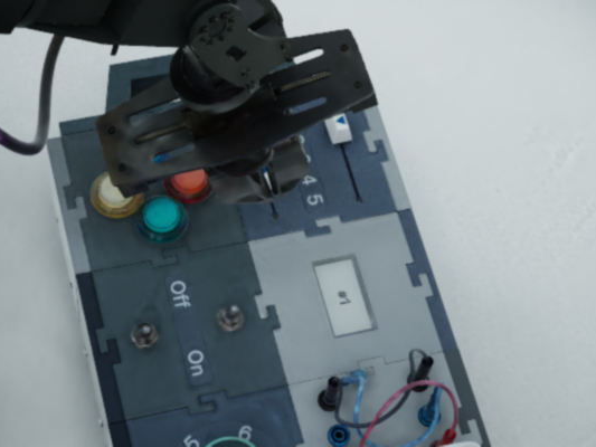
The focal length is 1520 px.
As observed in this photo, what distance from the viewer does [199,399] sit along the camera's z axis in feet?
2.984

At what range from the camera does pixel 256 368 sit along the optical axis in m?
0.922

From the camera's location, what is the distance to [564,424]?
101.8 centimetres

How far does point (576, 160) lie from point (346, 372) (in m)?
0.292

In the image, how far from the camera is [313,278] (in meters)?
0.953

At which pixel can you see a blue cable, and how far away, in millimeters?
[428,431], 874 millimeters

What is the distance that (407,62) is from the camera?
1140mm

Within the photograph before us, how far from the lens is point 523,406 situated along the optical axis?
1.021 metres

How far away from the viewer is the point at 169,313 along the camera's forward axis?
0.933 metres

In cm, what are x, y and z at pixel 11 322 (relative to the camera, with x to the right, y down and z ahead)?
(-19.2, 6.6, 101.2)

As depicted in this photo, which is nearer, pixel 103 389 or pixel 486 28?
pixel 103 389

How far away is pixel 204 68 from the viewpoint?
2.463ft

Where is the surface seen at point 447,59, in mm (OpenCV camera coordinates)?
(113, -124, 1145)

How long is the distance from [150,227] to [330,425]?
0.168 metres

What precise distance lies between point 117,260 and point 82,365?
3.79 inches

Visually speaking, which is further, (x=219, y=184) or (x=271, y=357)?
(x=271, y=357)

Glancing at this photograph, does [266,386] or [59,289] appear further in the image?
[59,289]

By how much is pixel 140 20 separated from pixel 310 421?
321 millimetres
